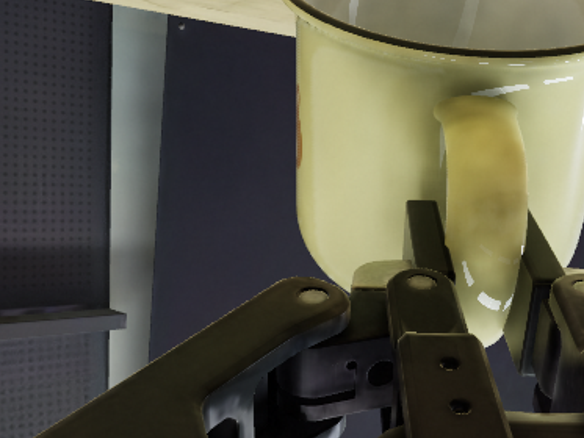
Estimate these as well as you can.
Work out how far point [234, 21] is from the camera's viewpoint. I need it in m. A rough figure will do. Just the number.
0.35
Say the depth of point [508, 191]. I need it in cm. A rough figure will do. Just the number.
14
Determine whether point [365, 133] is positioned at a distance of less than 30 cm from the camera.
yes
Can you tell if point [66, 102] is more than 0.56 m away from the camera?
yes
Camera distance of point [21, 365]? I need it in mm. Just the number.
842
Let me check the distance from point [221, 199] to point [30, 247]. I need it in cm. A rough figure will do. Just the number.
22
